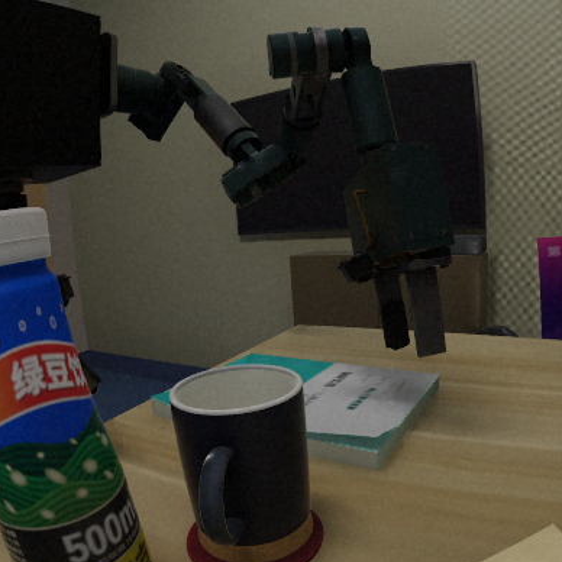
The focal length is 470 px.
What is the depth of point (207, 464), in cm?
21.5
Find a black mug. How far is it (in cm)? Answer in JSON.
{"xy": [249, 438], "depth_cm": 23.2}
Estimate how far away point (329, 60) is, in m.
0.370
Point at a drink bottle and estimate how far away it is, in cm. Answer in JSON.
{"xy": [41, 454], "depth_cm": 15.7}
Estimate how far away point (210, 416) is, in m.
0.227
